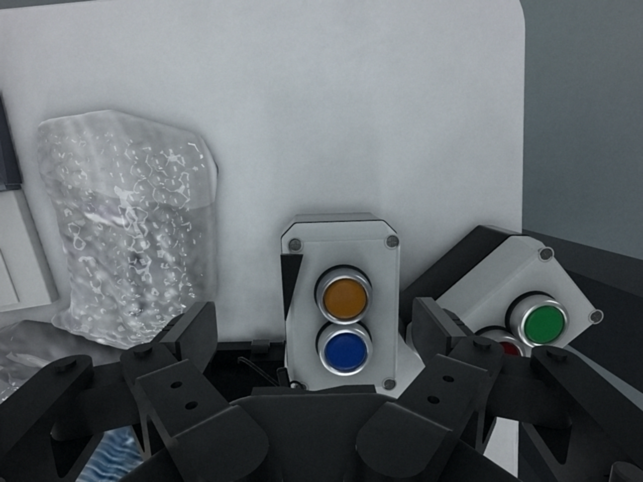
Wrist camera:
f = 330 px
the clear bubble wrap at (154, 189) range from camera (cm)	21.4
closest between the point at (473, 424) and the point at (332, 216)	point at (473, 424)
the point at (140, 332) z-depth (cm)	22.9
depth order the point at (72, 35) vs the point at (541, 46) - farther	point at (541, 46)
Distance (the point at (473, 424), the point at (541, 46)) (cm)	114.2
